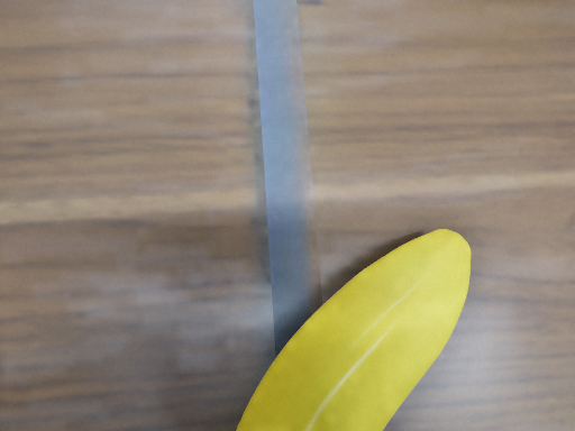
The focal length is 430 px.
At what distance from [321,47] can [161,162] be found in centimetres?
7.9

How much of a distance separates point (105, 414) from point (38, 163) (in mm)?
94

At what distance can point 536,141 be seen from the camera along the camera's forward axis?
6.77 inches

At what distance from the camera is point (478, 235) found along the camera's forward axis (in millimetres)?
163

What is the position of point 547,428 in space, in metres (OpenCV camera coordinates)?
(0.090, 0.074, 0.150)

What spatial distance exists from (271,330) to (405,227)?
6.3cm

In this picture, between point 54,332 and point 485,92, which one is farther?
point 485,92

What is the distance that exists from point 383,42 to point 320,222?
0.08m

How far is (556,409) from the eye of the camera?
0.15 m

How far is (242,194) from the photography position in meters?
0.16

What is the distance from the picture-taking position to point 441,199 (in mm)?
166

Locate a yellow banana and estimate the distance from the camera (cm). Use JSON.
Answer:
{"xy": [329, 384], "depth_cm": 11.8}

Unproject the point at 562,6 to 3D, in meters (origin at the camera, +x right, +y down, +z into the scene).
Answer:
(0.117, -0.089, 0.185)

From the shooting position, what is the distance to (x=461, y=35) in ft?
0.59

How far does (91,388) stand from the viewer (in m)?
0.15

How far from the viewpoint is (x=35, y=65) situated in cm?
17.0

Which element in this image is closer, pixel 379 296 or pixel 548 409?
pixel 379 296

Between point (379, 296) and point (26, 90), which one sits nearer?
point (379, 296)
